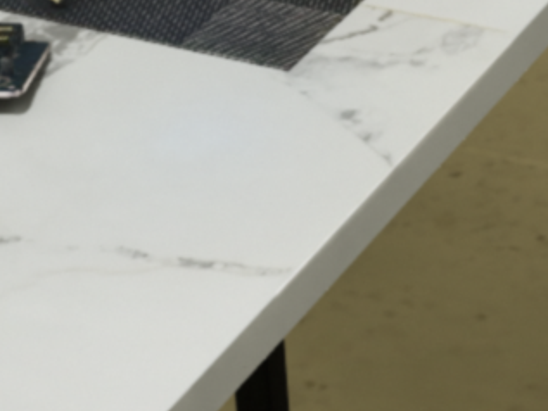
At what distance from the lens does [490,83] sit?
96.2 cm

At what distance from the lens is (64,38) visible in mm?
995

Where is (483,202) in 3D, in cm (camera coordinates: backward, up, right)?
(-238.4, 0.2, 18.4)

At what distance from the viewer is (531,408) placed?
2120mm

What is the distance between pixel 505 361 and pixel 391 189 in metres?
1.288

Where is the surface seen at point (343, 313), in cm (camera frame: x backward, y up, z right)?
(-224.9, -8.9, 5.7)

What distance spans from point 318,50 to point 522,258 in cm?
134.7

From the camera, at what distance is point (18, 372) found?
81.3 centimetres

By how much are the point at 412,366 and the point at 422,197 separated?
260 mm

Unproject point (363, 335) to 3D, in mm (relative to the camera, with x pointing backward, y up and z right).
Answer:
(-2219, -106, 73)

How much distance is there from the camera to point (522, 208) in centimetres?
237.3

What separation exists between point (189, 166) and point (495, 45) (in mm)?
131

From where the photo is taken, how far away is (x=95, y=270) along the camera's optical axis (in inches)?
33.81

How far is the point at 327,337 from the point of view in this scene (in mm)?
2220

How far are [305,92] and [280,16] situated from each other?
0.190 ft

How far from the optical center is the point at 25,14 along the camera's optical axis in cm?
101.2

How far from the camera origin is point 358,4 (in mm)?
1004

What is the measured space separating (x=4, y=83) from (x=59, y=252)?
0.101 m
